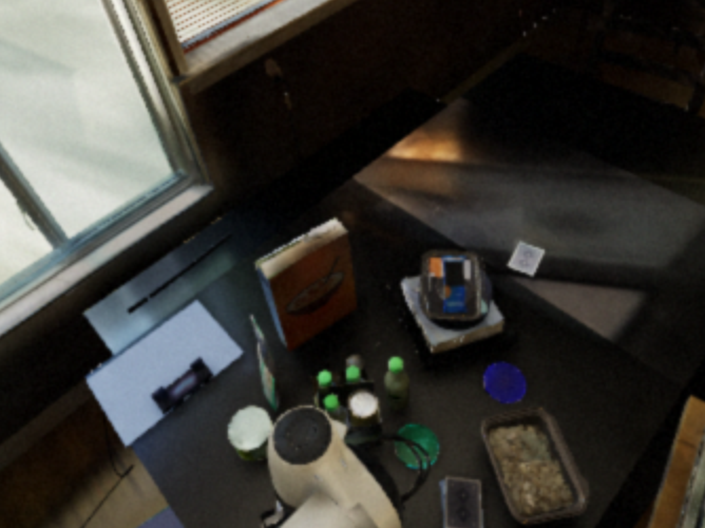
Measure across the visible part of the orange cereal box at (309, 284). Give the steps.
Actual size ~ 19.7 cm
Opposite edges: (270, 307), (350, 262)
Size in the image = sqrt((350 - 270)**2 + (307 - 262)**2) = 92 px
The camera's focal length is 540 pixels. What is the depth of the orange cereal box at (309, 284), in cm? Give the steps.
Distance from the camera = focal length * actual size / size in the image = 540 * 19.7 / 92 = 115.6 cm
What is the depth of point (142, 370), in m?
1.246
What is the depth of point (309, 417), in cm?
63.0
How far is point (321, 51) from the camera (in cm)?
206.7
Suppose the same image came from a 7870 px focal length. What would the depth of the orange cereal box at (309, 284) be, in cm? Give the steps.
Distance from the camera = focal length * actual size / size in the image = 7870 * 19.7 / 92 = 1685.2 cm
